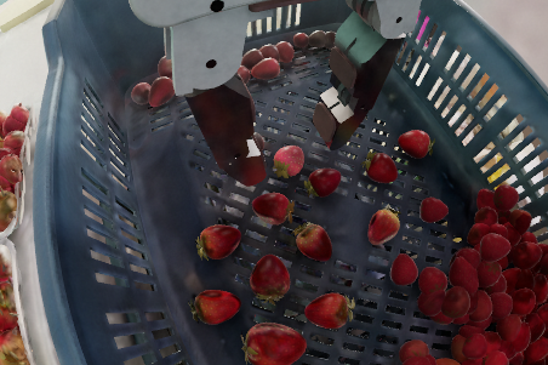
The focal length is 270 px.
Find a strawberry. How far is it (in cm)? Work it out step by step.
Position in the image: (389, 226)
Edge pixels: (368, 224), (400, 227)
Size in the image = sqrt((400 - 368)**2 + (227 - 224)**2) = 32 px
Physical size ~ 2.9 cm
Distance = focal length * physical size / size in the image = 270 * 2.9 / 32 = 24.5 cm
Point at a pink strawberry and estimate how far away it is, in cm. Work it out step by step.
Position in the image: (294, 155)
Edge pixels: (284, 178), (292, 145)
Size in the image = sqrt((292 - 284)**2 + (178 - 145)**2) = 34 px
Physical size ~ 3.2 cm
Distance = focal length * physical size / size in the image = 270 * 3.2 / 34 = 25.4 cm
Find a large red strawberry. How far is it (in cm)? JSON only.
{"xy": [275, 346], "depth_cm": 16.8}
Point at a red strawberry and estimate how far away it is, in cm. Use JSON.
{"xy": [220, 302], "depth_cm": 19.0}
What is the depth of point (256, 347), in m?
0.168
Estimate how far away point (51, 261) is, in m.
0.081
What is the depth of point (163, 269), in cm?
21.5
